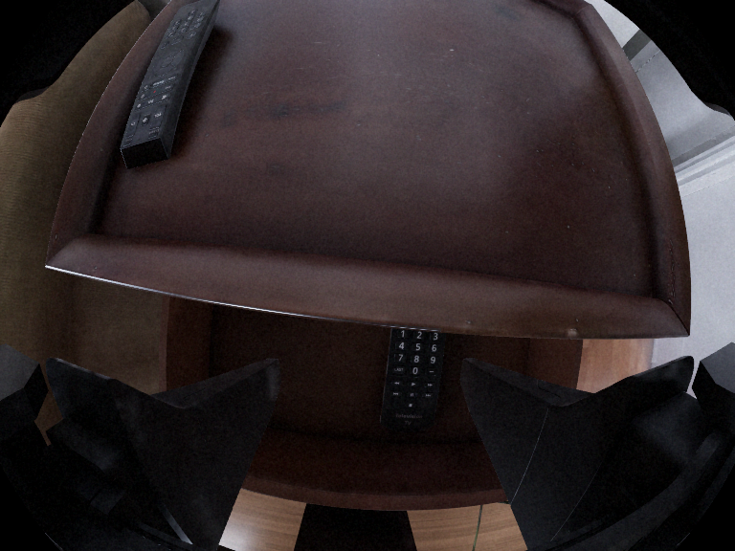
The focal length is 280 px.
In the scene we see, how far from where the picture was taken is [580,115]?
166 mm

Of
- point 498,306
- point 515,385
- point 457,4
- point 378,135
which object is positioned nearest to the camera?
point 515,385

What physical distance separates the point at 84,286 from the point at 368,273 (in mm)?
488

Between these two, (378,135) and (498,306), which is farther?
(378,135)

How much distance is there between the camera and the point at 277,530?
691 mm

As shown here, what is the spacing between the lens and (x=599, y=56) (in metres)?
0.175

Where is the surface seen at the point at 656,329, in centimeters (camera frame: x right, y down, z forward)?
(19.8, 3.7, 12.1)

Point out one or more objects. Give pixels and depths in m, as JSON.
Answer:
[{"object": "black slim remote control", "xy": [174, 76], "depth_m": 0.137}]

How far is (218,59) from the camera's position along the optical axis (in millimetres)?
162

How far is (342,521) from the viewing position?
0.648 ft

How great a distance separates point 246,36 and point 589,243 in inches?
12.26

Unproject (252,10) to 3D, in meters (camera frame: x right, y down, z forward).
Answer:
(-0.110, -0.254, 0.171)

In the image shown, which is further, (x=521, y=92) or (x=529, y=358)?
(x=529, y=358)

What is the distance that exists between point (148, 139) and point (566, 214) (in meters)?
0.282

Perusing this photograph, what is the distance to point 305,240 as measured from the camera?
0.147 metres

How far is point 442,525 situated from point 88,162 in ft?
4.039

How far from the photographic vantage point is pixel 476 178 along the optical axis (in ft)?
0.504

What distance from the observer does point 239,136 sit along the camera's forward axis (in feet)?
0.502
